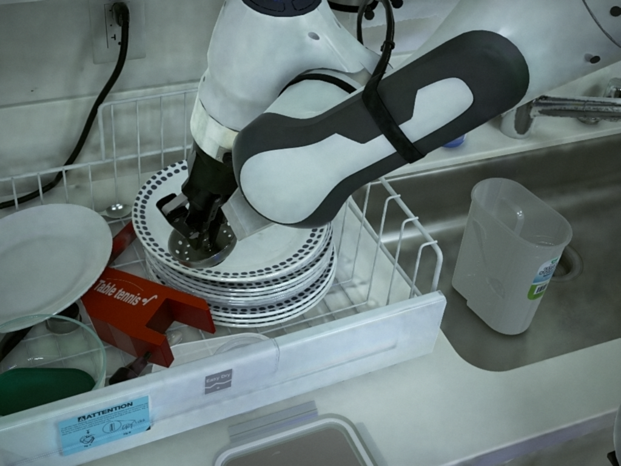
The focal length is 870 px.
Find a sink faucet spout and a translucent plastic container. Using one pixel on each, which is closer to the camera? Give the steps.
Sink faucet spout: at (546, 104), depth ≈ 146.8 cm
Translucent plastic container: at (513, 281), depth ≈ 130.3 cm
Compare the depths: 130.3 < 146.8
Closer to the camera: translucent plastic container
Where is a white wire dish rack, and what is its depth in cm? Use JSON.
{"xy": [402, 325], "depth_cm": 101.9}
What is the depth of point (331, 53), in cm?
70.8
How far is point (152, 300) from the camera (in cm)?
107.1
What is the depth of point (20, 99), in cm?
120.7
